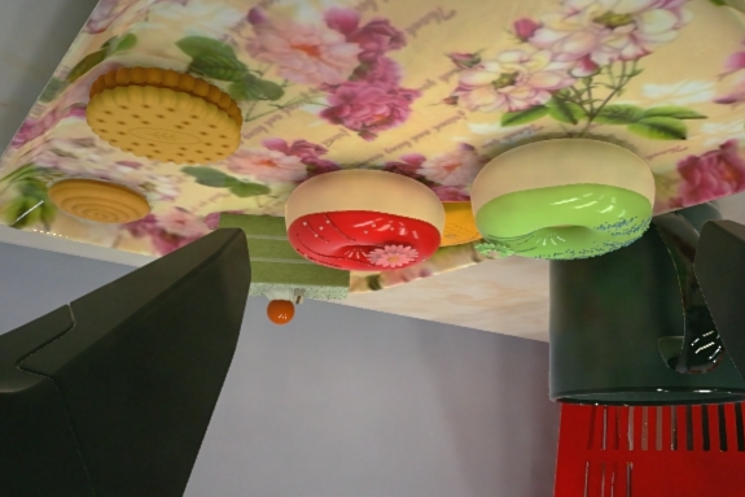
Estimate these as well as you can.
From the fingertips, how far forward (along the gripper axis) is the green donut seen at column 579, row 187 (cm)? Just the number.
9.9
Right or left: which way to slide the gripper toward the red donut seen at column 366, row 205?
left
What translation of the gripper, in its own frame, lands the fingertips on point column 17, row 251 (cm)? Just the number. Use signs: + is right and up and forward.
(-25.7, -13.6, +24.4)
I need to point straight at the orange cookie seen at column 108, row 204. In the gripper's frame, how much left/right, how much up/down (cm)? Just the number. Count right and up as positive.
(-14.4, -6.1)
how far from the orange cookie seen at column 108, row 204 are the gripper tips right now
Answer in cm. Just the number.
21.7
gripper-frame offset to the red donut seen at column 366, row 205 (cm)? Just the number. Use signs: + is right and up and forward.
(-2.9, -4.8, +12.2)
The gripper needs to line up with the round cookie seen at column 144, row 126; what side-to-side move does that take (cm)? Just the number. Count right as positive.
-9.6
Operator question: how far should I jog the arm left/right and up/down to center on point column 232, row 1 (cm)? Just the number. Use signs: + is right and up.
(-5.7, +3.3)
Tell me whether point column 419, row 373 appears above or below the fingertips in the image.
Below.
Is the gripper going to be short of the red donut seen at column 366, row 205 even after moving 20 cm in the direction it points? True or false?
False.
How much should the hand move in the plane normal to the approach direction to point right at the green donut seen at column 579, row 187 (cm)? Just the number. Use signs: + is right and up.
(+4.6, -3.1)
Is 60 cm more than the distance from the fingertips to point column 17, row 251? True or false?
True.
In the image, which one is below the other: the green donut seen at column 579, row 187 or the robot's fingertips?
The robot's fingertips.
